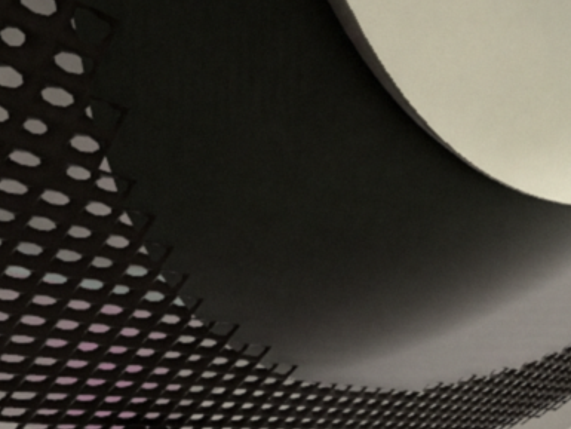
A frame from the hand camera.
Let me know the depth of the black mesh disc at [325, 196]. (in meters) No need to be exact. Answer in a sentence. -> The camera is 0.08 m from the black mesh disc at [325, 196].
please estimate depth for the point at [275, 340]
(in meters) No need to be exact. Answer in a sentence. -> It's roughly 0.10 m from the lens.
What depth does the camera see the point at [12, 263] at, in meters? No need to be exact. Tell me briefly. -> Estimated at 0.06 m.
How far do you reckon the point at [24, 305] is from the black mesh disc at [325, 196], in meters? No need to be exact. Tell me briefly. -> approx 0.05 m
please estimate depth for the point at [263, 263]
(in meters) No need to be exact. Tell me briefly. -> 0.08 m, roughly.
